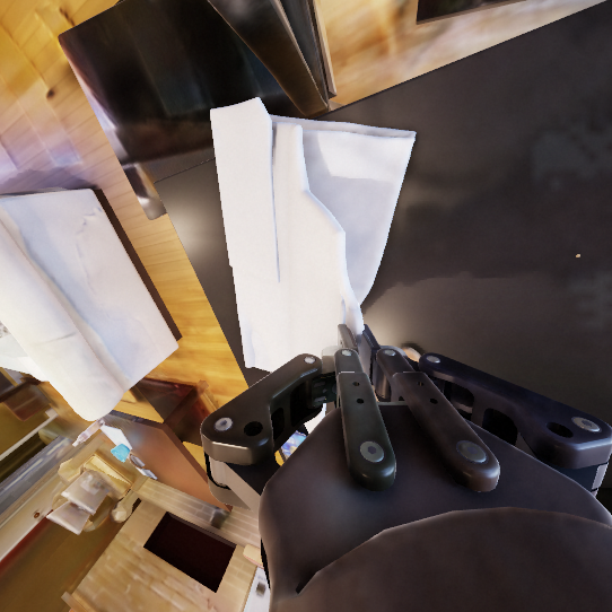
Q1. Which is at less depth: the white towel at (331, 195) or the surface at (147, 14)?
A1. the white towel at (331, 195)

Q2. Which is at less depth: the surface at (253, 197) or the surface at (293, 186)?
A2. the surface at (293, 186)

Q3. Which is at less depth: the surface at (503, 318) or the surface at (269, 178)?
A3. the surface at (269, 178)

